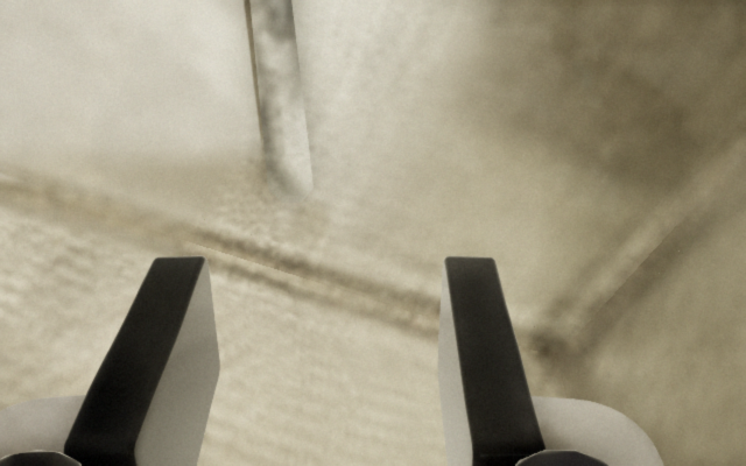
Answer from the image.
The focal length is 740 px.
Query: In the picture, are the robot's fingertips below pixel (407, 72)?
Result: Yes.
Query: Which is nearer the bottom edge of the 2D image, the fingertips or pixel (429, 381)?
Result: Pixel (429, 381) is closer to the bottom edge than the fingertips.
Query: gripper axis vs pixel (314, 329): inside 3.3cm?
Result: no
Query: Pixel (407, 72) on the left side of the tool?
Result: no
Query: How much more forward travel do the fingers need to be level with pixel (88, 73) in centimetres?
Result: Looks like 10.5cm.
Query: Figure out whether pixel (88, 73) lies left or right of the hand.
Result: For pixel (88, 73), it's left.
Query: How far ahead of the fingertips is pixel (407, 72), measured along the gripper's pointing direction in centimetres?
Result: Roughly 10.6cm.
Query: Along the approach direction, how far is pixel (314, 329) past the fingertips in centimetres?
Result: About 9.6cm, forward only.
